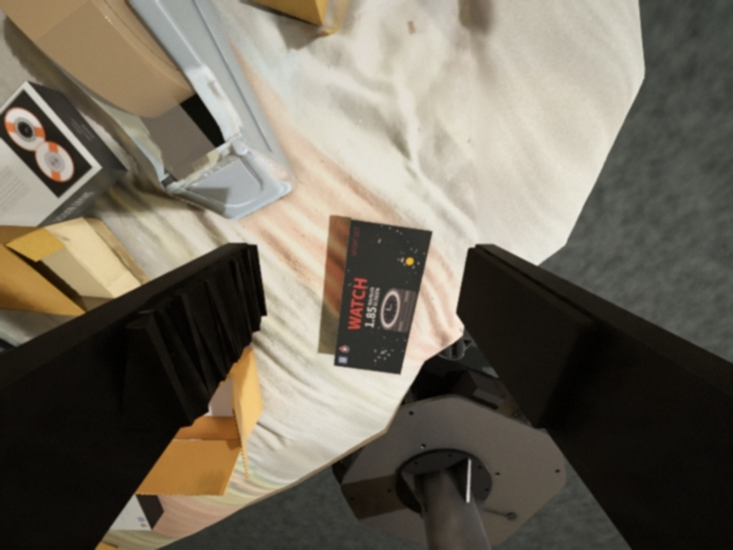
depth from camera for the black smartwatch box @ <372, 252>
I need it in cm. 27.3 cm
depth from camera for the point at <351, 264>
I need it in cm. 27.8 cm
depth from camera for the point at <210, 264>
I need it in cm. 5.9 cm
